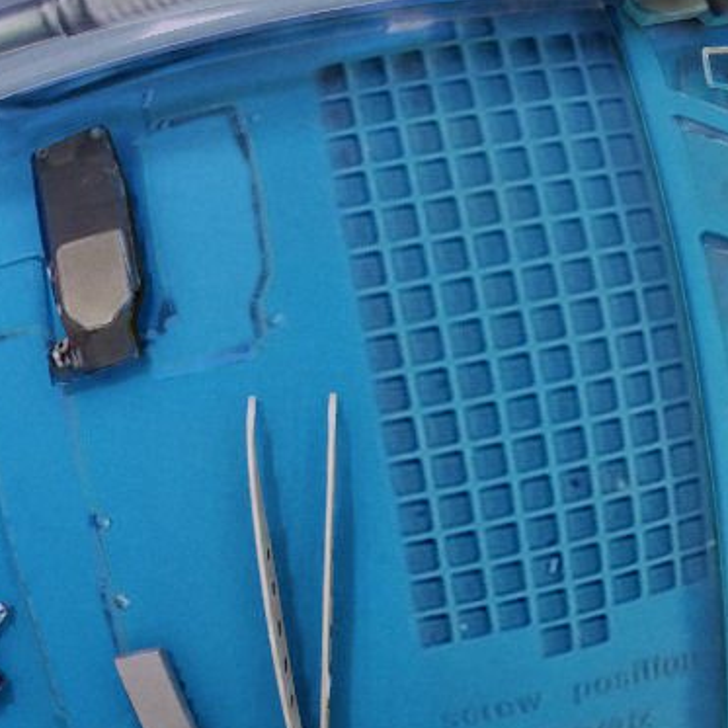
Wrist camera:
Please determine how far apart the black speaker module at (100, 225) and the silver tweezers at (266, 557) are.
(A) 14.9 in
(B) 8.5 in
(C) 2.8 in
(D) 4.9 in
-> C
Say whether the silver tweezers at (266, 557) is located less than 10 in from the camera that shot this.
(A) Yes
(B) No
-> A
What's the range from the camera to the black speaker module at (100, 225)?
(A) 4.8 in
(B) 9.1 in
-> A
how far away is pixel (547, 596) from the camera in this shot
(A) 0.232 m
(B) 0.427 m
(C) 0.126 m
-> C
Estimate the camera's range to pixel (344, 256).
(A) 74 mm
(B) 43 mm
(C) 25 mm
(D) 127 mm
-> D
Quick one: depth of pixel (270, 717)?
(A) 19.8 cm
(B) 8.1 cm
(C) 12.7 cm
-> C
